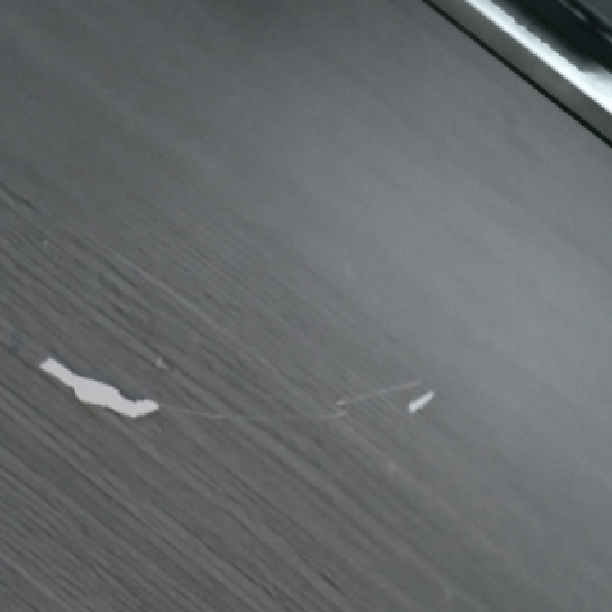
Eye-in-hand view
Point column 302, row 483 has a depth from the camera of 21.1 cm.
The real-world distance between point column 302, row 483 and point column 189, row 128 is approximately 10.7 cm.
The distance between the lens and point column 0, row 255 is 21.6 cm.
